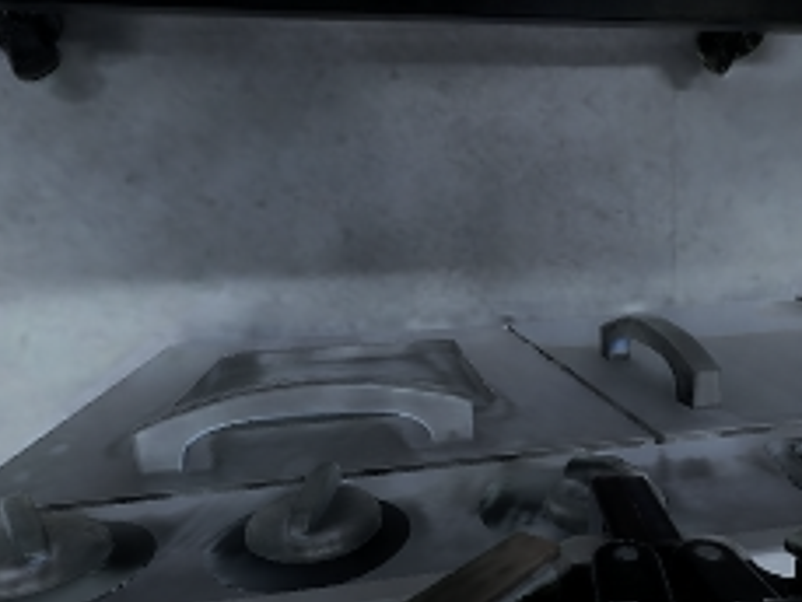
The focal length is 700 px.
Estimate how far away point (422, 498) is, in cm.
22.2
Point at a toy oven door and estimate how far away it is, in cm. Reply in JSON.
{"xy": [152, 435], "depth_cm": 24.9}
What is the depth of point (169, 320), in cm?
54.6
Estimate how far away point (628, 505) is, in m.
0.15
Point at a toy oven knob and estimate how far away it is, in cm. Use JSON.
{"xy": [281, 523], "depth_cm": 19.1}
